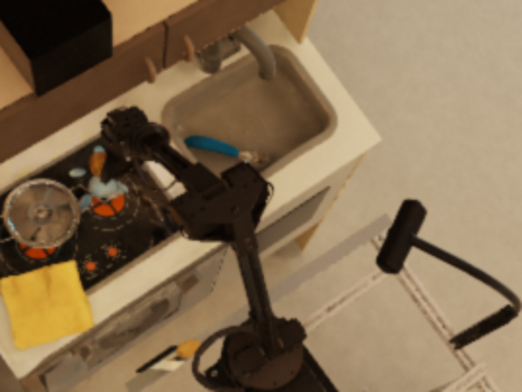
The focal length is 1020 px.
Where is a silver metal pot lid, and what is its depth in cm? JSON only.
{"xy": [51, 206], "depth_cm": 145.2}
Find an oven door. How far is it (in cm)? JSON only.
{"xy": [154, 317], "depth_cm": 164.1}
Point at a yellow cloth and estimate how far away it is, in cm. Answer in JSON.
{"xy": [47, 303], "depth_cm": 144.4}
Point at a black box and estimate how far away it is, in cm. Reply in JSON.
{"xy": [39, 6], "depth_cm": 100.2}
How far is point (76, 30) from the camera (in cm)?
100.6
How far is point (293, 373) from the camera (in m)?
1.359
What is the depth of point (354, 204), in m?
2.332
